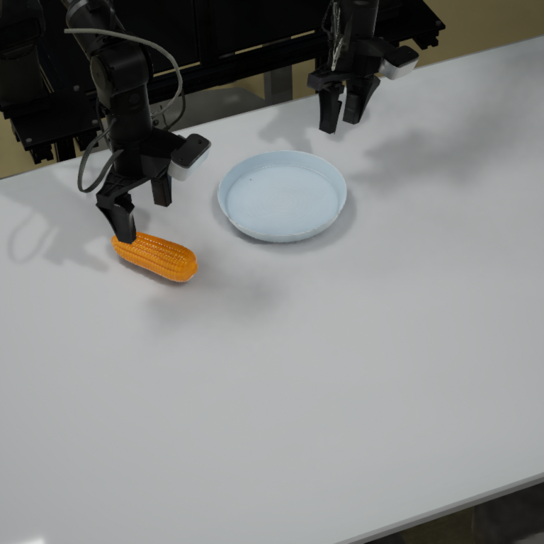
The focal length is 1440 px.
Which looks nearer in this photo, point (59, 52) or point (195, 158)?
point (195, 158)

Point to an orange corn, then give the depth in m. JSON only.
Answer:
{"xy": [180, 264], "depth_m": 1.863}

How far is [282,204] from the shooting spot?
199.2 centimetres

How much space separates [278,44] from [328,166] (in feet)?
1.407

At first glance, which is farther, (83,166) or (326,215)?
(326,215)

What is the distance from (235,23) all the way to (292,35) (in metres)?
0.101

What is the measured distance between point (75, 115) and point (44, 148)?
0.075 metres

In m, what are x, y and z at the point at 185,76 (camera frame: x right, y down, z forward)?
(-0.140, -0.317, 2.325)

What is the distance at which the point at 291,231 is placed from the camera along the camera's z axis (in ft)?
6.404

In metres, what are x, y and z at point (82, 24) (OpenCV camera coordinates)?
(-0.229, -0.299, 1.733)

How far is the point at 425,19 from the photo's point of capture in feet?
7.709

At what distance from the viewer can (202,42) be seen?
7.569 feet

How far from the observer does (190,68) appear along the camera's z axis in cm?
234.0

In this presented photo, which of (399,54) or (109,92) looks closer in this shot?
(109,92)

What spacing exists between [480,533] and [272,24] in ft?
3.093

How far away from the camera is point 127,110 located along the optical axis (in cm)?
174.1

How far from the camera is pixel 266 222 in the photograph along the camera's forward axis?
196.7 cm

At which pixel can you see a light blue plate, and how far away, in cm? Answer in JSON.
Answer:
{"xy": [307, 186], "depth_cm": 201.6}

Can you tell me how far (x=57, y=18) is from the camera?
8.010 feet
